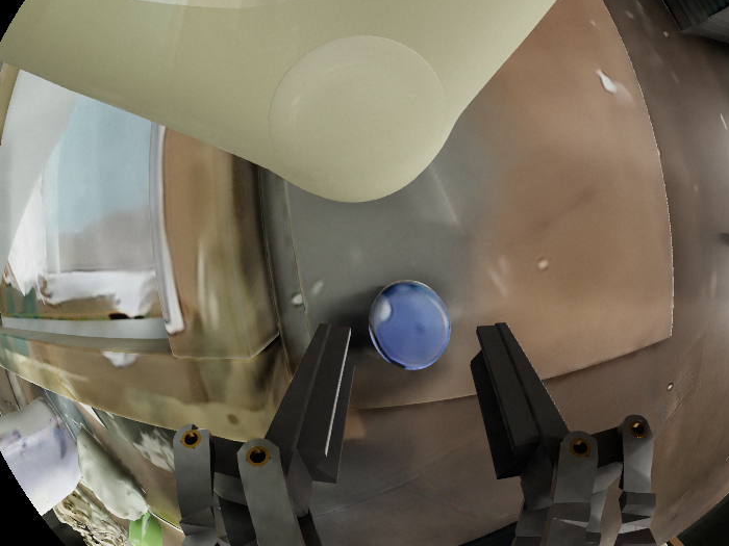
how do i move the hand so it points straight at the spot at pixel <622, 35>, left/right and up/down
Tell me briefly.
Roughly 14.7 cm to the right and 16.2 cm up.
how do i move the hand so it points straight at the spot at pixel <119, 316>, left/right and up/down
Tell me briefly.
Roughly 18.4 cm to the left and 1.1 cm down.
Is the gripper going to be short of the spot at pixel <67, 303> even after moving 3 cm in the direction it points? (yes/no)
no
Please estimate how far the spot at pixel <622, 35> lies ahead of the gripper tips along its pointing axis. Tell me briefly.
Around 8.7 cm to go.
